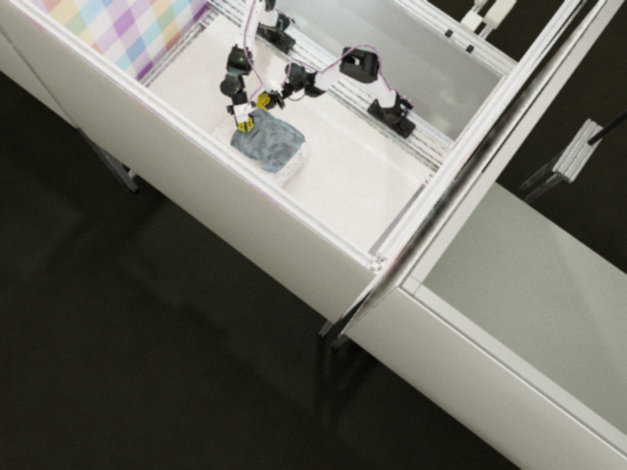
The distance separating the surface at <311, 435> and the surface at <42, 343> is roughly 1.36 metres.
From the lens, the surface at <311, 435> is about 2.80 metres away.
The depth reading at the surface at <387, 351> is 1.91 metres.
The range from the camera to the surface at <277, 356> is 2.88 metres.
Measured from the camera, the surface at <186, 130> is 1.34 metres away.
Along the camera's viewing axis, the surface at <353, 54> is 2.03 metres out.
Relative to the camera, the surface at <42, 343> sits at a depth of 2.84 metres.
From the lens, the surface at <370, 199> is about 2.31 metres away.
